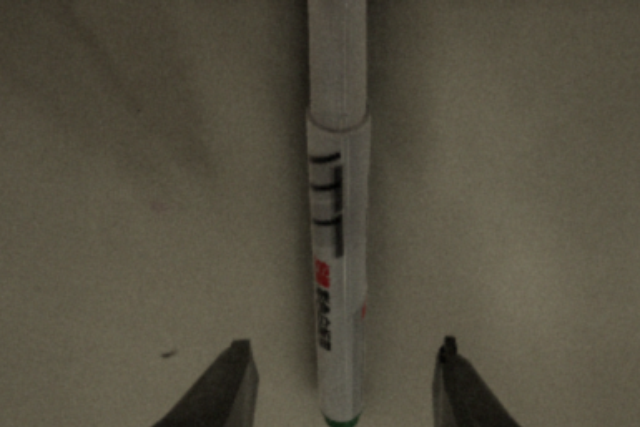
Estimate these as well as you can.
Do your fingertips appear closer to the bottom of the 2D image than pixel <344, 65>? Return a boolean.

true

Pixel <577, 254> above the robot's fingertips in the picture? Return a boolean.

true

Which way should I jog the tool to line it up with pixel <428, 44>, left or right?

right

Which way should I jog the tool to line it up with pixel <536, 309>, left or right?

right

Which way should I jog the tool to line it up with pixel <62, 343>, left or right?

left

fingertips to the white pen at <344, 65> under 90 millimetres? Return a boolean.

true

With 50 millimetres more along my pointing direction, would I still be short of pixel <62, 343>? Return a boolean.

false

